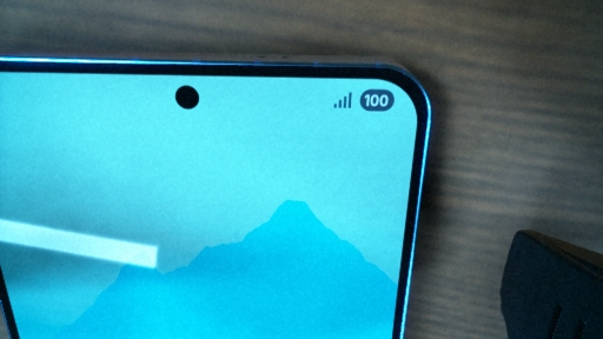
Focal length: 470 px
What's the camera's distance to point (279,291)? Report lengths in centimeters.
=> About 7.9cm.
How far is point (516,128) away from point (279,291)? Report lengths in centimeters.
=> I'd say 4.8cm.
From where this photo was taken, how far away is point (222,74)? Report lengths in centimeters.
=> The depth is 6.5cm.
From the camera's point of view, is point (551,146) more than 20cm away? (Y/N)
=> N
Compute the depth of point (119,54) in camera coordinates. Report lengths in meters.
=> 0.067m.
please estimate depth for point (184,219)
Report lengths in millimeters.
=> About 74mm.
